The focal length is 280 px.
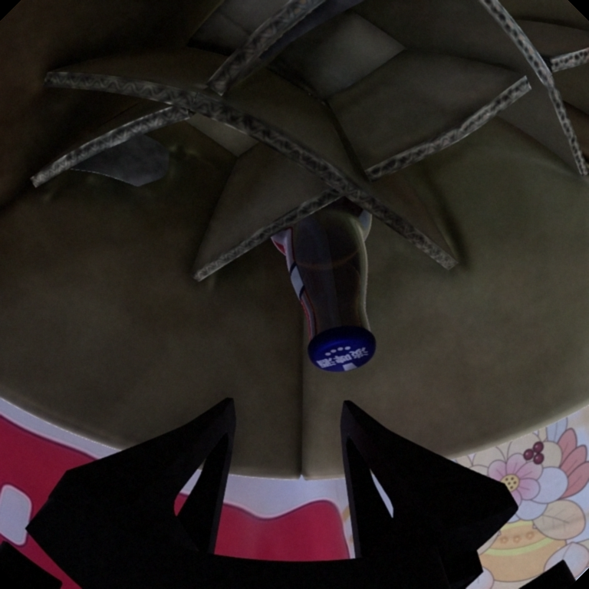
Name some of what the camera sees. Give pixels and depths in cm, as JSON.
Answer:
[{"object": "cardboard divider insert", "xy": [374, 50], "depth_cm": 16.5}]

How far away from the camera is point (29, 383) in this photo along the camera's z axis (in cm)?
6.9

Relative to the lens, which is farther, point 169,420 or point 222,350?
point 222,350

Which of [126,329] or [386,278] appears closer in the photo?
[126,329]

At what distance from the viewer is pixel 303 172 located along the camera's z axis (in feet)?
0.439

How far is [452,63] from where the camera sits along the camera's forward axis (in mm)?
100

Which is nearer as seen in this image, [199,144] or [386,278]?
[386,278]

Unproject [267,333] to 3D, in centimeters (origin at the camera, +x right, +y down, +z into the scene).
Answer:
(-1.8, 2.5, 17.7)

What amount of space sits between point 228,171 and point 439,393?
0.771 feet

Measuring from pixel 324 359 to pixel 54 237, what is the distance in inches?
5.53

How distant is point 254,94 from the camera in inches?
3.95

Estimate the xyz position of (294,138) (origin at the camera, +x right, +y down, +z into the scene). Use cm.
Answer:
(0.0, -5.6, 8.8)

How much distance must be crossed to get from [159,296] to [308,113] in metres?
0.131

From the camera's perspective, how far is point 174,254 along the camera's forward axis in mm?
151

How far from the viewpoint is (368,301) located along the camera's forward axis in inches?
6.91

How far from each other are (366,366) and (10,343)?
17.9 centimetres

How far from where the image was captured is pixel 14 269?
0.078 meters

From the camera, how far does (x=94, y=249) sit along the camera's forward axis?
114mm
